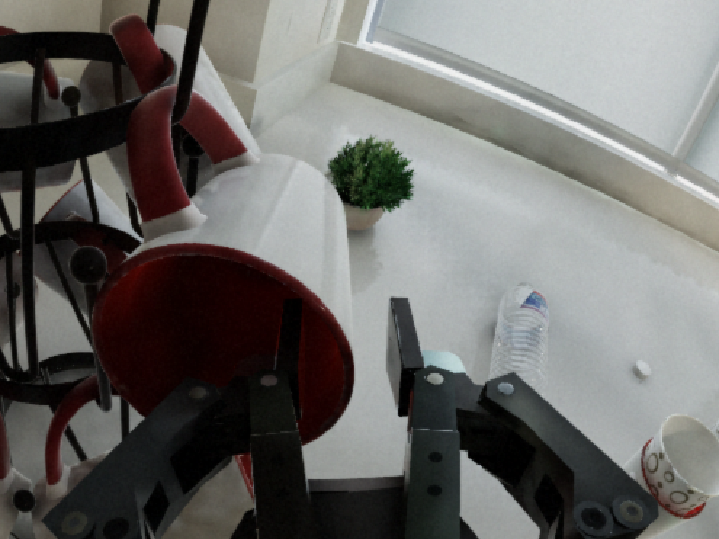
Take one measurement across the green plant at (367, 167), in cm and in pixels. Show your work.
Actual span ≈ 10.7 cm
Edge pixels: (356, 140), (386, 210)
Apparent span = sqrt((386 - 356)^2 + (210 - 140)^2) = 76 px
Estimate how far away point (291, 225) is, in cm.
15.9
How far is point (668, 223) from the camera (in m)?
1.052
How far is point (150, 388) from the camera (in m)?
0.169
